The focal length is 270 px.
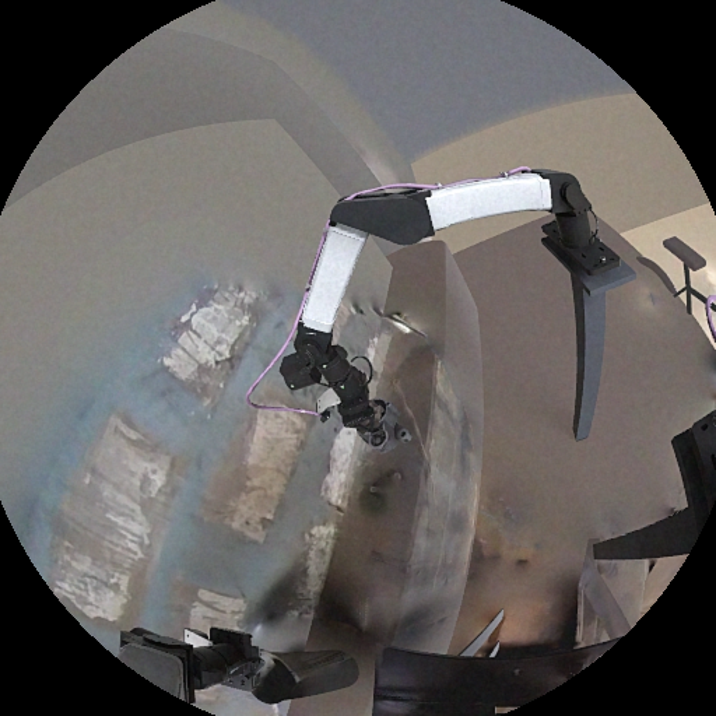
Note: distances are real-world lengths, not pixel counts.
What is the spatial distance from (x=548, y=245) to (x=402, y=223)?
0.348 metres

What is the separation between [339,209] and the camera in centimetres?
28.9

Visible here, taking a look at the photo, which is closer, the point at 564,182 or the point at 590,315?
the point at 564,182

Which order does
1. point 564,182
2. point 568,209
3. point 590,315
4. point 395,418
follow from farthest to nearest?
1. point 395,418
2. point 590,315
3. point 568,209
4. point 564,182

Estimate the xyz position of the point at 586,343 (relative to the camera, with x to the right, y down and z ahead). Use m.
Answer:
(0.510, -0.033, 0.437)

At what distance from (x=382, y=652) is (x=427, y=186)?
1.883 feet

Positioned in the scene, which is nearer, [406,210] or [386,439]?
[406,210]

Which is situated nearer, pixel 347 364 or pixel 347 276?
pixel 347 276

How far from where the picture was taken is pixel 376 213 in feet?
0.959

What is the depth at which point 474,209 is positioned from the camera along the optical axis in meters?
0.296

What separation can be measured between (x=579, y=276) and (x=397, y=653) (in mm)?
575

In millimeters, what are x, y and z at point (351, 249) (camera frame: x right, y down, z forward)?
(-9, -149, 343)

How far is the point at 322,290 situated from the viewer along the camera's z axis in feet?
1.272

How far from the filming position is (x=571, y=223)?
0.287 meters

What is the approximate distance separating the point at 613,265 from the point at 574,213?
9.8 cm

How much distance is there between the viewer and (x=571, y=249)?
0.318 metres

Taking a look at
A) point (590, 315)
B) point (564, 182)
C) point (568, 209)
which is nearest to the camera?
point (564, 182)

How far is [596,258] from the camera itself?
27.3 centimetres

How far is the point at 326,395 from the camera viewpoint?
22.83 inches

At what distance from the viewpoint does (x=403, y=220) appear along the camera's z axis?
29.7 cm

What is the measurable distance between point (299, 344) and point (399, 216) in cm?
26.0

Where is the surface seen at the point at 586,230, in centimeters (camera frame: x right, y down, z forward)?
(37.1, -20.8, 28.1)

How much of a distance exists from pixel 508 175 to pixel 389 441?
0.541m
